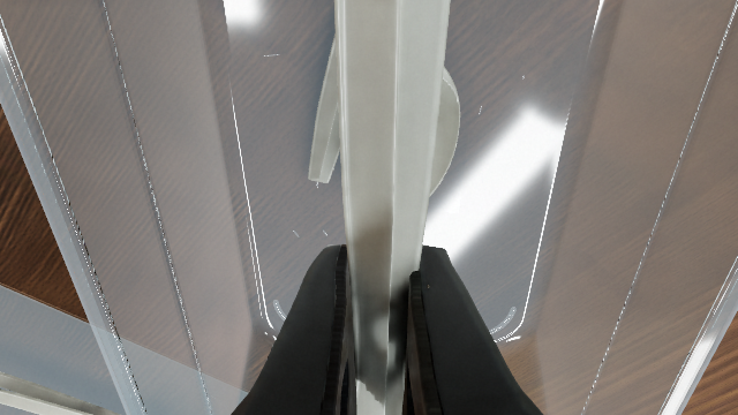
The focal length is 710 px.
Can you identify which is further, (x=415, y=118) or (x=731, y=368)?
(x=731, y=368)

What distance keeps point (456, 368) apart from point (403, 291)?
0.021m

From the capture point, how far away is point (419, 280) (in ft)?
0.284

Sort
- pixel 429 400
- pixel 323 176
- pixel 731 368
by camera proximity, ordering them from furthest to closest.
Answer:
pixel 731 368 → pixel 323 176 → pixel 429 400

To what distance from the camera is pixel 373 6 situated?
0.212 feet

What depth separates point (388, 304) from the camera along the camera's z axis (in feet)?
0.282

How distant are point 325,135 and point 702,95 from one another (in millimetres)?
116

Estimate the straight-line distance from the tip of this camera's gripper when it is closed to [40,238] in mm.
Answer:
218

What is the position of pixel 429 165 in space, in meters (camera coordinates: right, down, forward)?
(0.007, -0.005, 0.079)

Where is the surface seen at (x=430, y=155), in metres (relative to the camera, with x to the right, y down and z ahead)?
(0.007, -0.006, 0.078)

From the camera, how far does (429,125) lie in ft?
0.248

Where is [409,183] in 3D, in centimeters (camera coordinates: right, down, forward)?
(0.4, -0.3, 7.7)

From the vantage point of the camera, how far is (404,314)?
92 mm

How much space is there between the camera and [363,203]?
0.079m

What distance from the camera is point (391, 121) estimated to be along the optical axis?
7.0 cm

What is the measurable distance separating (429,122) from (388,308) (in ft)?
0.079

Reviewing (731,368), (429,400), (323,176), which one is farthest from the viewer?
(731,368)

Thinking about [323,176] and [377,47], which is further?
[323,176]

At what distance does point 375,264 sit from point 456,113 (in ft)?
0.454

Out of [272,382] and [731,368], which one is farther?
[731,368]

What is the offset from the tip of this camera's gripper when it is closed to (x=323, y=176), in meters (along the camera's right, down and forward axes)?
(-0.018, -0.022, 0.143)

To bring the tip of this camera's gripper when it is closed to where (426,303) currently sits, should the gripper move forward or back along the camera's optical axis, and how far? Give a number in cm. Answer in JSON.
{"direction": "back", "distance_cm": 1.9}

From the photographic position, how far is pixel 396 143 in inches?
2.82

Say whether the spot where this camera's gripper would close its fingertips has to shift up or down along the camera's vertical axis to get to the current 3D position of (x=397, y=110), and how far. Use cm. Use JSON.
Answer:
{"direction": "up", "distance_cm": 2.1}

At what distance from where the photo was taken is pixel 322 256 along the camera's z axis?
0.306 feet
